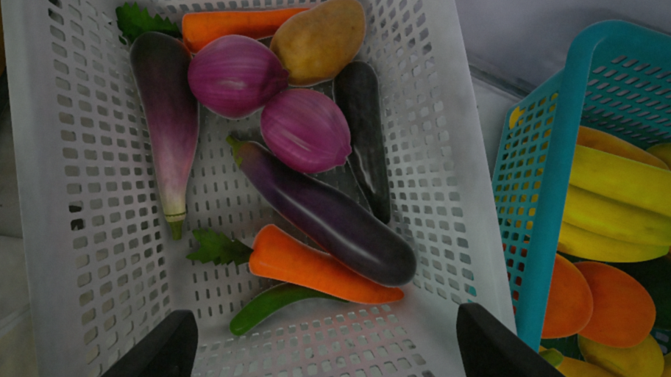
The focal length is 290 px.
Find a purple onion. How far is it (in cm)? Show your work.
Location: (288, 118)
Opposite edges: (291, 88), (319, 172)
Span in pixels = √((319 - 291)² + (172 - 88)²) = 89 px
Real span ≈ 6.8 cm
Depth = focal length × real span / span in pixels = 290 × 6.8 / 89 = 22.2 cm
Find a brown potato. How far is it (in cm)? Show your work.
Location: (316, 40)
Opposite edges: (307, 10), (338, 73)
Span in pixels = √((338 - 307)² + (73 - 10)²) = 70 px
Real span ≈ 5.6 cm
Depth = focal length × real span / span in pixels = 290 × 5.6 / 70 = 23.2 cm
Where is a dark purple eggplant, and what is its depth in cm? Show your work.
Location: (352, 231)
Opposite edges: (226, 137), (411, 281)
Span in pixels = √((411 - 226)² + (281 - 137)²) = 234 px
Real span ≈ 19.1 cm
Depth = focal length × real span / span in pixels = 290 × 19.1 / 234 = 23.7 cm
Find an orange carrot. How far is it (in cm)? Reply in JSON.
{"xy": [300, 264], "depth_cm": 22.8}
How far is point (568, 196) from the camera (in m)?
0.24
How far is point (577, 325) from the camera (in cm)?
22.2
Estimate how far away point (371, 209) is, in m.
0.26
